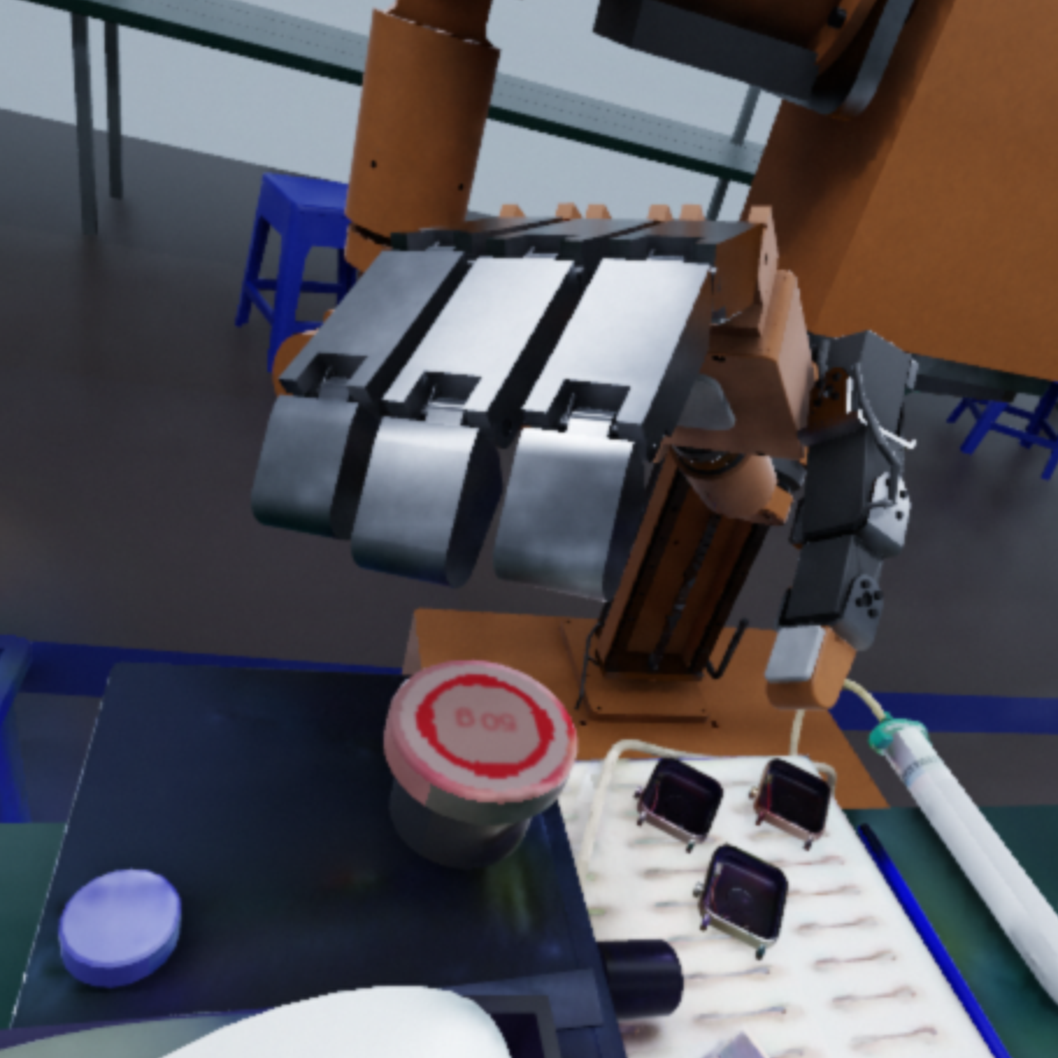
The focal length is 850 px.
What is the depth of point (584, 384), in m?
0.213
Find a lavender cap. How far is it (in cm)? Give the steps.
Position in the image: (124, 945)
Edges: (119, 871), (119, 985)
Span in the image = 985 - 871 = 114 px
Actual span ≈ 3.1 cm
Distance from the camera = focal length × actual span / span in the image = 850 × 3.1 / 114 = 23.1 cm
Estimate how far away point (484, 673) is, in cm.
30.6
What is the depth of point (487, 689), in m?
0.299
